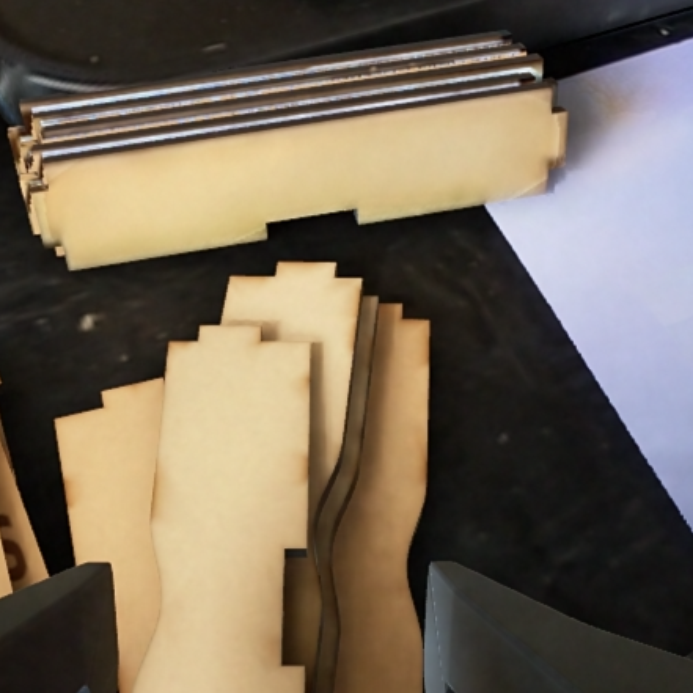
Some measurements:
**Question:** Camera-wise, the point at (377,616) or the point at (516,102), which is closer?
**Answer:** the point at (377,616)

**Question:** Is the strip at (359,385) less than 98 mm from the camera? True or false?
**Answer:** false

**Question:** How far from the camera would you say the point at (11,373) is?
**Answer:** approx. 165 mm

